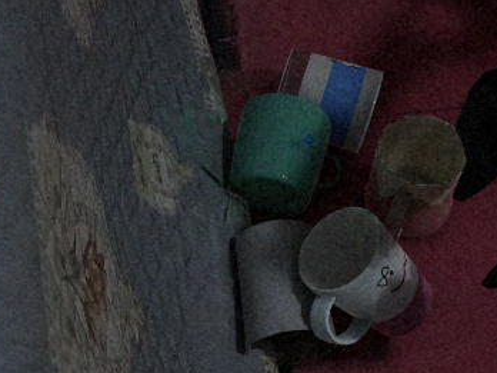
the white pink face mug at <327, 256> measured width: 94 millimetres
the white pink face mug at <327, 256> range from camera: 740 millimetres
